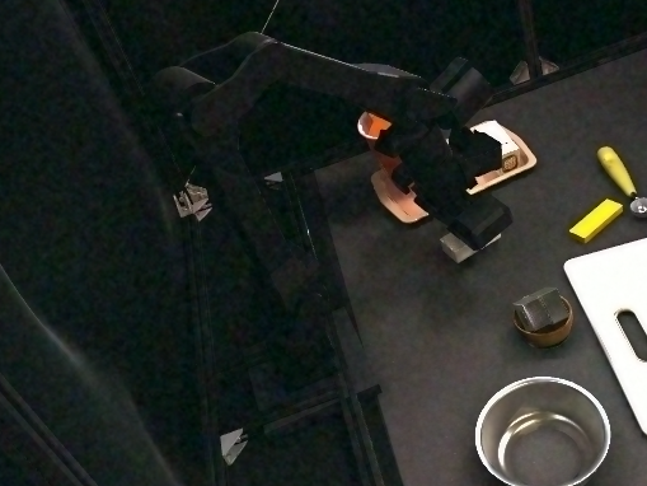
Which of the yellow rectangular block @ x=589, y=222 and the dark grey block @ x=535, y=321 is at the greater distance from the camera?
My answer is the yellow rectangular block.

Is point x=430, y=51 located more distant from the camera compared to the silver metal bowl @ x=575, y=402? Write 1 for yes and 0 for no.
1

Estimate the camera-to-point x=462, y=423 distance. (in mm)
853 mm or so.

